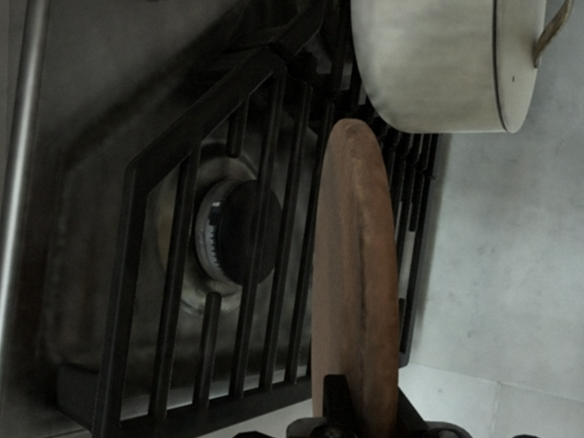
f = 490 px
gripper lateral delta to the white lid at (516, 11): Right: 0.143 meters
end effector to the white lid at (516, 11) axial: 0.209 meters
Image vertical correction to aim the gripper at the white lid at (516, 11): Up
